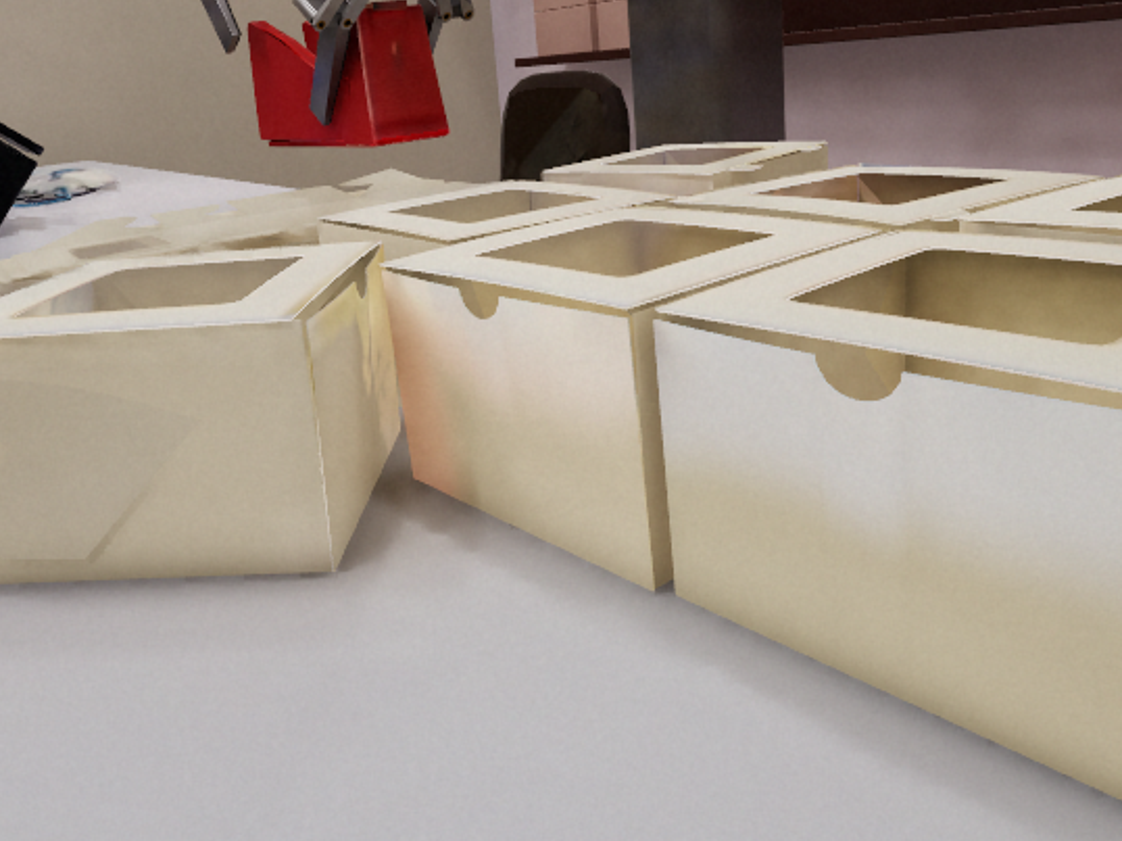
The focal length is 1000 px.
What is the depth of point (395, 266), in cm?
36.8
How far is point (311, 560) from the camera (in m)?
0.327
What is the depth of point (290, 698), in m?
0.265
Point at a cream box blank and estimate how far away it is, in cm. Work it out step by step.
Pixel: (305, 211)
Edge pixels: (12, 257), (443, 181)
Span in the image = √((443 − 12)² + (257 − 181)²) = 438 px
Actual span ≈ 43.9 cm
Depth = focal length × actual span ÷ span in the image = 1000 × 43.9 ÷ 438 = 100.2 cm
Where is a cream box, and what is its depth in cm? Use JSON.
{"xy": [1008, 401], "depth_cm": 19.8}
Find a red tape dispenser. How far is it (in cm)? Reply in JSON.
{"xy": [399, 86], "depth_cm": 65.9}
